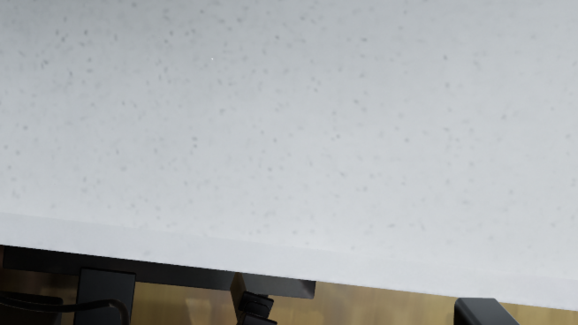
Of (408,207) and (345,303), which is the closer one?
(408,207)

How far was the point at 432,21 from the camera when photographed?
586 mm

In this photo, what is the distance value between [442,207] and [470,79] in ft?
0.263

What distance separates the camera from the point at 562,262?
61.4cm

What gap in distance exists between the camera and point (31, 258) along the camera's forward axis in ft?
4.344

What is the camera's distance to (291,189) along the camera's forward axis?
1.924ft

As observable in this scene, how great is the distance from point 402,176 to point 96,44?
202mm

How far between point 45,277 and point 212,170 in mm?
909

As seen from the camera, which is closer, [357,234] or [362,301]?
[357,234]

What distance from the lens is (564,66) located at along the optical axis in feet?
1.968

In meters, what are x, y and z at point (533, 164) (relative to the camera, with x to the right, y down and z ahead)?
(0.151, 0.001, 0.604)

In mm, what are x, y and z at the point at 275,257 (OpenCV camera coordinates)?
(-8, 58, 590)

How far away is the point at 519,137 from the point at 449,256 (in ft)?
0.280

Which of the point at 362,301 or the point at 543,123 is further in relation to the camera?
the point at 362,301

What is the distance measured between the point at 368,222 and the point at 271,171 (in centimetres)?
6.8

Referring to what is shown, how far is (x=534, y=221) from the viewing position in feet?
1.996

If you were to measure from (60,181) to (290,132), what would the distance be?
5.57 inches

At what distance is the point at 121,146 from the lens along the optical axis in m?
0.570

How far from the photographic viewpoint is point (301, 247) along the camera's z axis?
1.940 feet

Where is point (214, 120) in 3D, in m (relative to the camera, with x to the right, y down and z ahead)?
(-0.045, -0.025, 0.576)

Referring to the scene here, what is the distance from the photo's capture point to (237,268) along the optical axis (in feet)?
1.928
